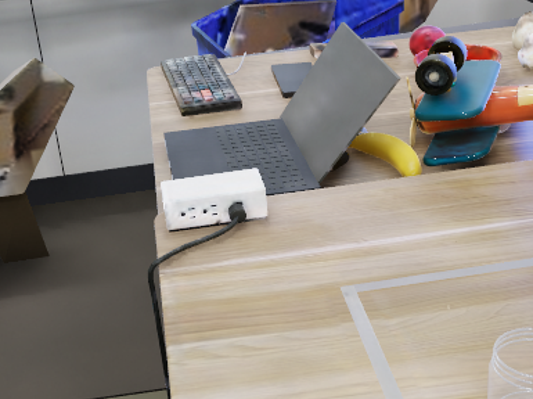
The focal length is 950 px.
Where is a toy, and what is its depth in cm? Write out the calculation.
Position in the image: (442, 108)
Endpoints: (415, 75), (495, 138)
Size in pixels = sqrt((495 - 415)^2 + (138 - 75)^2) = 102 px
Real size ≈ 15.8 cm
Distance from the camera = focal length * real size / size in pixels = 950 * 15.8 / 102 = 147.2 cm
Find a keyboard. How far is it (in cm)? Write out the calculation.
Position in the image: (205, 74)
Endpoints: (170, 88), (231, 80)
Size in pixels = sqrt((231 - 170)^2 + (88 - 80)^2) = 62 px
Real size ≈ 12.0 cm
Distance from the camera = focal length * real size / size in pixels = 950 * 12.0 / 62 = 183.9 cm
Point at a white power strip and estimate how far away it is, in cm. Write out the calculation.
Position in the image: (249, 191)
Endpoints: (163, 207), (265, 193)
Size in pixels = sqrt((265 - 163)^2 + (207 - 193)^2) = 103 px
Real size ≈ 13.9 cm
Distance from the camera = focal length * real size / size in pixels = 950 * 13.9 / 103 = 128.2 cm
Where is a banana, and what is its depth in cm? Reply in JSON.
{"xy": [402, 153], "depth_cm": 145.2}
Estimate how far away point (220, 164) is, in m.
1.520
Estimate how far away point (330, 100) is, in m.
1.523
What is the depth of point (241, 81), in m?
1.915
